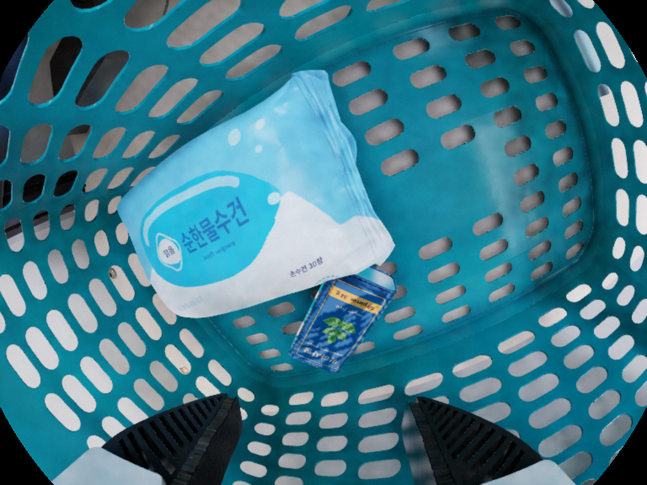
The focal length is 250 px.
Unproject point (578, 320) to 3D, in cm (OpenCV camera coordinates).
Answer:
(16.3, 5.0, 9.4)

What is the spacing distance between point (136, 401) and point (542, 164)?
0.963ft

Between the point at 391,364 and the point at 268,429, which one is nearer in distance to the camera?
the point at 391,364

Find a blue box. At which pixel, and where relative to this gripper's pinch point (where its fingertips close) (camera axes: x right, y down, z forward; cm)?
(364, 293), offset (2.3, -5.2, 3.6)

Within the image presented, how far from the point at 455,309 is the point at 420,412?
0.09 m

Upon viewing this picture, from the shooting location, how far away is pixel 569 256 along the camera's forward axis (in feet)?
0.41

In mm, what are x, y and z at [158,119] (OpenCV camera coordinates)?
(-73, -54, 85)

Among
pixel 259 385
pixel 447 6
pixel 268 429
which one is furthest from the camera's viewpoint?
pixel 268 429

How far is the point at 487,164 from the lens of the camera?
11.5 cm

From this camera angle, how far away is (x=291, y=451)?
5.18 inches

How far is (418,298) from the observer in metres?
0.15

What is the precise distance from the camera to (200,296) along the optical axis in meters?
0.11

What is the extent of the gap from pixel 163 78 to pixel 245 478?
233 millimetres

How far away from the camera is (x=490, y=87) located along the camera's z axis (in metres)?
0.10

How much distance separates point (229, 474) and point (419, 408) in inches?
5.81

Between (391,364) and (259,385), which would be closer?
(391,364)

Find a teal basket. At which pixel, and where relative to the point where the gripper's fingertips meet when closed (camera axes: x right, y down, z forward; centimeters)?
(459, 195), offset (7.7, -10.6, 3.0)

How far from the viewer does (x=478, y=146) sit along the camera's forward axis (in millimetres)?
112

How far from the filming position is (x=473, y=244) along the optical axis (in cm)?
13.3
